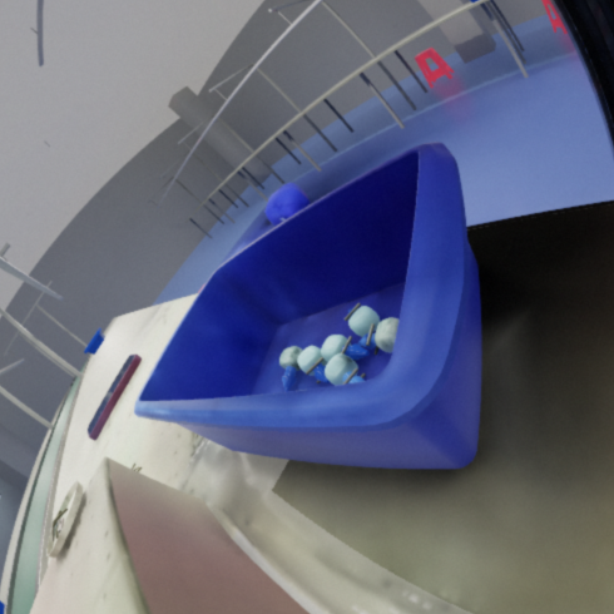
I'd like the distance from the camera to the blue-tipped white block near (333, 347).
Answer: 13.7 centimeters
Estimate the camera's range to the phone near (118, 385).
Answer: 45.1 centimeters
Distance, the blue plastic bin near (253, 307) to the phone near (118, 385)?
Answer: 38.7 centimeters
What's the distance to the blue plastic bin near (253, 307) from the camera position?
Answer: 19.8 centimeters
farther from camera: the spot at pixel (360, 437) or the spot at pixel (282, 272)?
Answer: The spot at pixel (282, 272)
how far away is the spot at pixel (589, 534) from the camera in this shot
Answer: 4.1 centimeters
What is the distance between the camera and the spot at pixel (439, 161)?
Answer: 8.2 centimeters
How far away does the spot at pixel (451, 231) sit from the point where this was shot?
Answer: 5.9 centimeters
